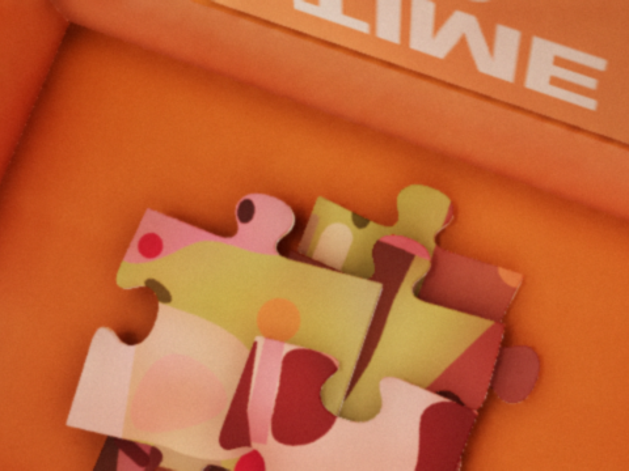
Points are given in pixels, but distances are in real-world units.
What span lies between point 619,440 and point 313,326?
0.219 feet

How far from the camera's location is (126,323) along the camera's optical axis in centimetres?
34.3

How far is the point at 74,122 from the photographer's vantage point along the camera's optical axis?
0.352 metres

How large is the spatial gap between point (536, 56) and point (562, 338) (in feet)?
0.278

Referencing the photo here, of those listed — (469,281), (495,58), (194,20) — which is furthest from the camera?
(469,281)

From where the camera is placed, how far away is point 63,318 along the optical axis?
345 mm

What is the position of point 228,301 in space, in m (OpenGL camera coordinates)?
(-0.018, -0.014, -0.329)

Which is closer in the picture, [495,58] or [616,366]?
[495,58]

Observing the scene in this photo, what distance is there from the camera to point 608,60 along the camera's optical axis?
0.843ft

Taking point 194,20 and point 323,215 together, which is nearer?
point 194,20

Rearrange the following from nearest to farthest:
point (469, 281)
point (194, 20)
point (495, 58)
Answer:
point (495, 58) < point (194, 20) < point (469, 281)

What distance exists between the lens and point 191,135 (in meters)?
0.349

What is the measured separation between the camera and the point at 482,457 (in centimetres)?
32.8

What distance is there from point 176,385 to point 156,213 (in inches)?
1.42

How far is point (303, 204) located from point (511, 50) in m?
0.088

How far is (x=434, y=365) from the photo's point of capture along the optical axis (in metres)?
0.323

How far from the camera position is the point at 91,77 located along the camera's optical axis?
1.161 feet

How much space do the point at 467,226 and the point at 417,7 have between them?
8.1 cm

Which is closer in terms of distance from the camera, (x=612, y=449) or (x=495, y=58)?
(x=495, y=58)

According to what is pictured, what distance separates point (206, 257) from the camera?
0.330 meters

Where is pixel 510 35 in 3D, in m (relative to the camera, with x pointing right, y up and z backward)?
(0.032, 0.033, -0.262)

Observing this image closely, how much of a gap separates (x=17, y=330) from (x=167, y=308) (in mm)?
37

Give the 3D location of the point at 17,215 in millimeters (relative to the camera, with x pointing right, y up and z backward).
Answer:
(-65, 4, -350)
